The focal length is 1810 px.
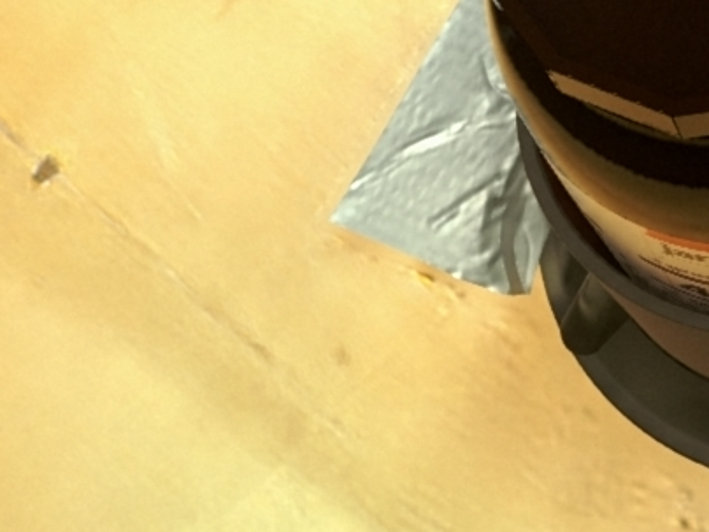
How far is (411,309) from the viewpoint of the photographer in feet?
1.136

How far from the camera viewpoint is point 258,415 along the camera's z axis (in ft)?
1.150

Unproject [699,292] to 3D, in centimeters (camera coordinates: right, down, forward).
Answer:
(4.9, 0.4, 25.6)

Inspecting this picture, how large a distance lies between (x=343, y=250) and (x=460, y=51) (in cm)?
4.6

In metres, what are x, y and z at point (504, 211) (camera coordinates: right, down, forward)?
(0.029, -0.010, 0.343)

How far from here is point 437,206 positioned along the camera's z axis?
350mm

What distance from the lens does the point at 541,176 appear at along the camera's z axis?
0.896 feet

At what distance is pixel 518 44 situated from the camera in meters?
0.224

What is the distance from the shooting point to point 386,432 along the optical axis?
0.341 m

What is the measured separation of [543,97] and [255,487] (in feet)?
0.479

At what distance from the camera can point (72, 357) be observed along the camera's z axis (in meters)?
0.367

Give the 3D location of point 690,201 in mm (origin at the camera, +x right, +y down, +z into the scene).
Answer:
(41, -8, 217)

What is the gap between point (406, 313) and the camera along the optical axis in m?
0.346

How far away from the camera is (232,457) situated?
350mm

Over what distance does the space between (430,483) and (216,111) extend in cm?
9.0
